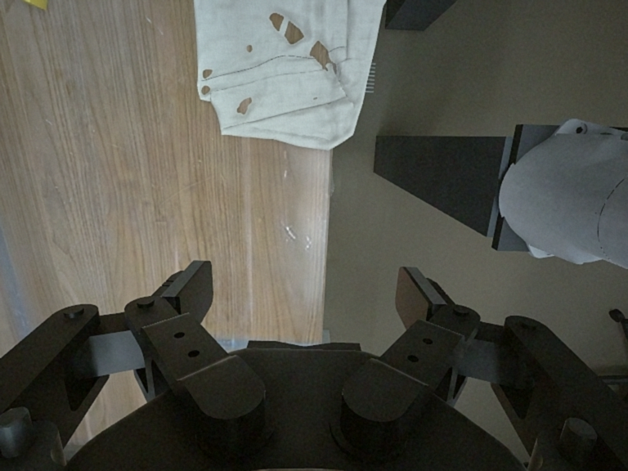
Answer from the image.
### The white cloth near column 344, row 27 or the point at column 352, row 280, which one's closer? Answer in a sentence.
From the camera's viewpoint, the closer of the point at column 352, row 280 and the white cloth near column 344, row 27 is the white cloth near column 344, row 27.

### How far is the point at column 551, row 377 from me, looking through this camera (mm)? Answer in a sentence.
Relative to the camera, the point at column 551, row 377 sits at a depth of 78 mm.

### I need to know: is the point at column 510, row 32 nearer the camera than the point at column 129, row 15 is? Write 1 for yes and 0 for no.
0

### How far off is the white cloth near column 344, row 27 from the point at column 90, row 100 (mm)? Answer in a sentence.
The segment joining the point at column 90, row 100 and the white cloth near column 344, row 27 has a length of 326 mm.

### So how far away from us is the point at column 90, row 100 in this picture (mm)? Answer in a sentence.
The range from the camera to the point at column 90, row 100 is 405 mm.

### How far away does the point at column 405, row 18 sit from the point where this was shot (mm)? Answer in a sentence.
Seen from the camera, the point at column 405, row 18 lies at a depth of 1035 mm.

